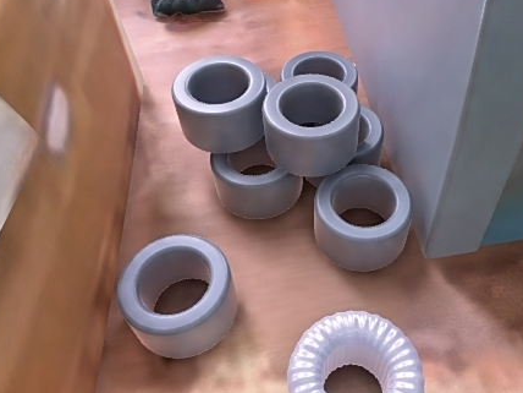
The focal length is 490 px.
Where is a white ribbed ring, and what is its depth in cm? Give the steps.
Location: (402, 381)
Edges: (287, 388), (423, 388)
Size in the image = 423 − 287 = 136 px
True size ≈ 6.3 cm
Depth = focal length × true size ÷ size in the image = 490 × 6.3 ÷ 136 = 22.7 cm
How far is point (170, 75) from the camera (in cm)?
43.3
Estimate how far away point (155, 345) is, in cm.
26.0
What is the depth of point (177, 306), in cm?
29.4
